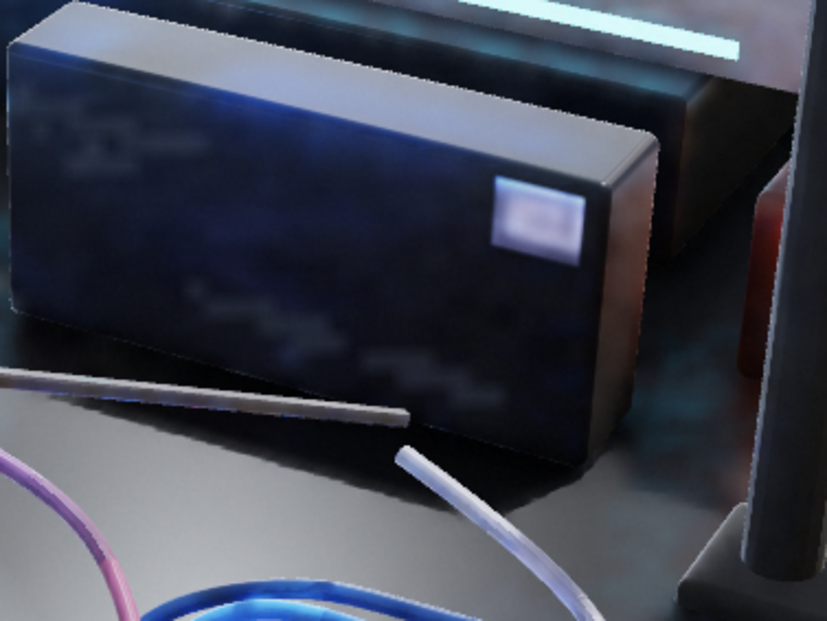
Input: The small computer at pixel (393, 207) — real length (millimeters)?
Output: About 216 mm, I think.
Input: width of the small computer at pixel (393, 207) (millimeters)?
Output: Around 108 mm across.
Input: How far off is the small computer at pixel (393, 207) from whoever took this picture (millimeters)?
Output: Its depth is about 970 mm.
